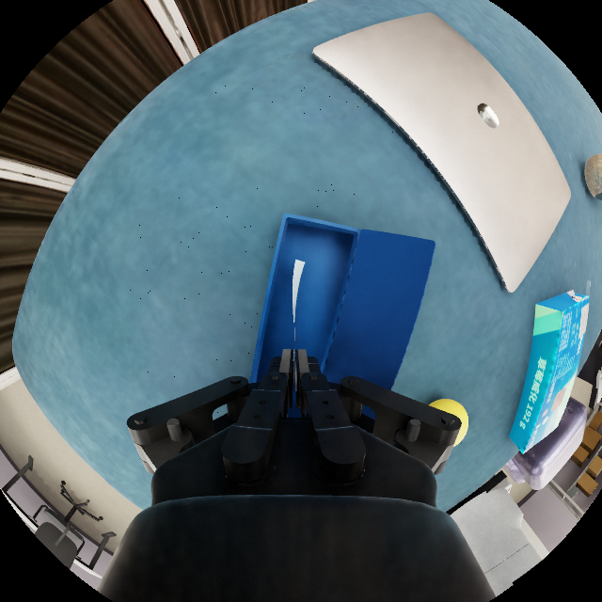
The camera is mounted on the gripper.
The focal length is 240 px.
Tell me the distance from the viewpoint to the silver laptop located at [483, 113]. Give it in metres.
That's 0.144 meters.
Tell me the distance from the viewpoint to the surface at [198, 418]. Give it in metres.
That's 0.083 meters.
Tell me the distance from the viewpoint to the surface at [342, 199]. Give it in metres.
That's 0.173 meters.
Tell me the distance from the viewpoint to the surface at [337, 386]. Give it in metres.
That's 0.114 meters.
Tell me the distance from the viewpoint to the surface at [411, 348]. Give it in metres.
That's 0.196 meters.
